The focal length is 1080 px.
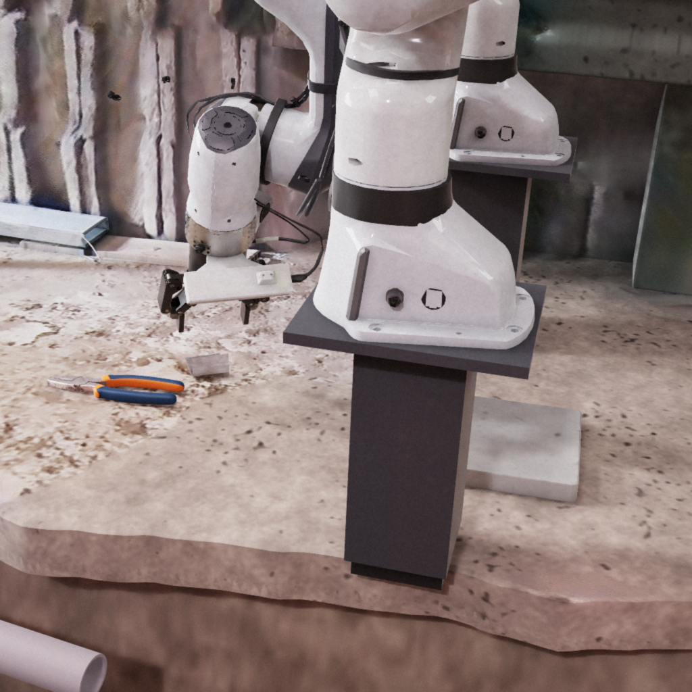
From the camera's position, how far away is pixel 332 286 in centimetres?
105.3

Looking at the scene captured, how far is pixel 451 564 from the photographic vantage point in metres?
1.217

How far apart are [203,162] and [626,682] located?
0.795 metres

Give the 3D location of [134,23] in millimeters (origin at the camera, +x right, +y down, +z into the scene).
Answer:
(-364, -555, 1855)

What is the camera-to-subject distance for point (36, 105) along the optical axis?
78.89 inches

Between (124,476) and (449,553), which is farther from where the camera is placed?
(124,476)

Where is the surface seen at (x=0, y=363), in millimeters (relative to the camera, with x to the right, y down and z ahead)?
(-514, 27, 1602)

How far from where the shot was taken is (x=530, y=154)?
5.125 ft

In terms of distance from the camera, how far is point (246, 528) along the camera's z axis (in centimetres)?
126.3

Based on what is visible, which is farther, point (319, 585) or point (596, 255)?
point (596, 255)

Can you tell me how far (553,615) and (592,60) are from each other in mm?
926

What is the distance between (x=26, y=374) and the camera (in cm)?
157.6

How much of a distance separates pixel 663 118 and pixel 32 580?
1231 millimetres

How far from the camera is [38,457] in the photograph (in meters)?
1.382

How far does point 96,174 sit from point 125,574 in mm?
997

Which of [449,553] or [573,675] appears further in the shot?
[573,675]

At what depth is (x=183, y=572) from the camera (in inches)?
49.79
